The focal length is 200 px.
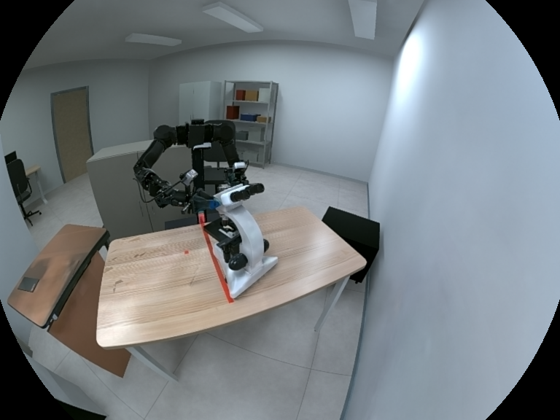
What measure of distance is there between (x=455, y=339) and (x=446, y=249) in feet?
1.205

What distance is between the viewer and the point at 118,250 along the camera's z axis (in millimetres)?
757

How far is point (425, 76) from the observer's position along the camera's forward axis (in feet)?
3.500

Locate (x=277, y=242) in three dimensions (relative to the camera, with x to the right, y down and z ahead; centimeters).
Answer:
(-1.3, 16.0, 98.8)

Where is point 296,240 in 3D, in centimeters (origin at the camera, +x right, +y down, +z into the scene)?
(8.3, 15.4, 101.9)

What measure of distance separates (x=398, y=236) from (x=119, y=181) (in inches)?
82.67

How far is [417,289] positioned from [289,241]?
679 millimetres

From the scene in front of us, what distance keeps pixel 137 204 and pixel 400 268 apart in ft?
6.345

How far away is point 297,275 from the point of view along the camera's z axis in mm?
810

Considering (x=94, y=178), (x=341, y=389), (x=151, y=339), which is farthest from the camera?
(x=94, y=178)

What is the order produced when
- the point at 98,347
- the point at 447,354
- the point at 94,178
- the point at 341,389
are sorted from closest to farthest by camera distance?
the point at 447,354, the point at 98,347, the point at 341,389, the point at 94,178

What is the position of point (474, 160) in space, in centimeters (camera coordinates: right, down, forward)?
(73.0, -18.5, 49.5)

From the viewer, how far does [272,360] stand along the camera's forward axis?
3.504 feet

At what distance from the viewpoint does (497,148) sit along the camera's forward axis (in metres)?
0.350

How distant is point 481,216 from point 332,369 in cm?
123.6

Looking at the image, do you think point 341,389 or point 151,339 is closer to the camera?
point 151,339

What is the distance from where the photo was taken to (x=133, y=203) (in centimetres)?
131.5

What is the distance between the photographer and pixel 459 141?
0.613 metres

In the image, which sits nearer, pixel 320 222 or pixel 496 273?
pixel 496 273

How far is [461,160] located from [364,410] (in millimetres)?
1232

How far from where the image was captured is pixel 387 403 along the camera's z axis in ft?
1.516

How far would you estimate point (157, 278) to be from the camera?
0.686 m
